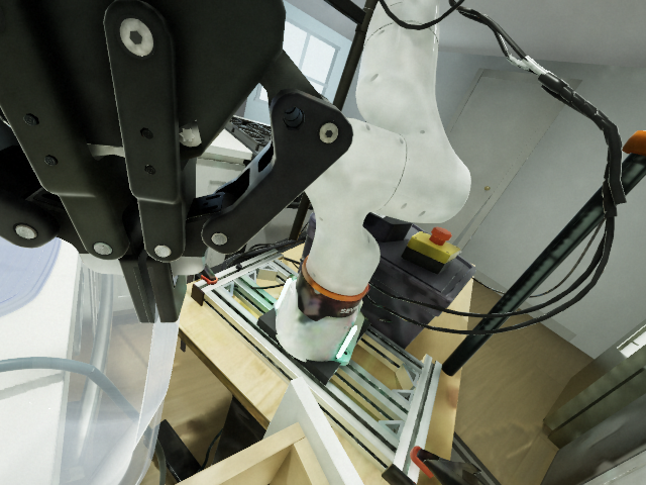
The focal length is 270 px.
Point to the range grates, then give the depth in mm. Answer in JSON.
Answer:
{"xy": [235, 122], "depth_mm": 1346}

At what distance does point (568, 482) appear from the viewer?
3.647ft

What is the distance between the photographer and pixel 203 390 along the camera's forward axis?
3.564 feet

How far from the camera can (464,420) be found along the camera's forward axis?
1.48m

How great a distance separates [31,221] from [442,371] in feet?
2.47

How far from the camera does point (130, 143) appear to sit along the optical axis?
0.06 metres

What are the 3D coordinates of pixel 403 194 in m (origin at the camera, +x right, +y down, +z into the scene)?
(0.100, -0.060, 0.347)

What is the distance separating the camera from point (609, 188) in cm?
27.0

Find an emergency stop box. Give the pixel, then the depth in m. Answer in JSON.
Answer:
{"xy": [425, 250], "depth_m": 0.604}

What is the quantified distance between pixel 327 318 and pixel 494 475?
4.816 feet

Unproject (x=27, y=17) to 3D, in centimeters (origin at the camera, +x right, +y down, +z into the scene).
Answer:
(-5.5, -4.2, 4.6)

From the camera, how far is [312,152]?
7.4cm

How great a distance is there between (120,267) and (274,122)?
7.6cm

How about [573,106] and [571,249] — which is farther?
[571,249]

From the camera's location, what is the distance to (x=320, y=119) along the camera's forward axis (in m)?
0.07

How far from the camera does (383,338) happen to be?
2.025 ft

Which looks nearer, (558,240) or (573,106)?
(573,106)

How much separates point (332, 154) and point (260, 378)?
0.49 metres
